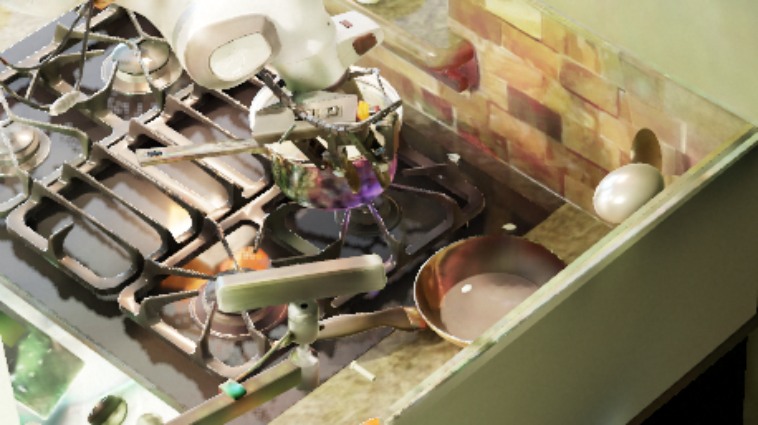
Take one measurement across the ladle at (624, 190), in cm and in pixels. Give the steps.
Real size ≈ 8.5 cm
Edges: (597, 212), (654, 167)
Apparent size = √((654 − 597)² + (212 − 167)²) = 73 px
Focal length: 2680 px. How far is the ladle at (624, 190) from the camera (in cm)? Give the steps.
Distance = focal length × real size ÷ apparent size = 2680 × 8.5 ÷ 73 = 312.1 cm
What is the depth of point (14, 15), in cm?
378.8
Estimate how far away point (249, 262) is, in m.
3.432
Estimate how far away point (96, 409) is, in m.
3.245
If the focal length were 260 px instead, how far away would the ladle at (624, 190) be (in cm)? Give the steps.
Distance = focal length × real size ÷ apparent size = 260 × 8.5 ÷ 73 = 30.3 cm
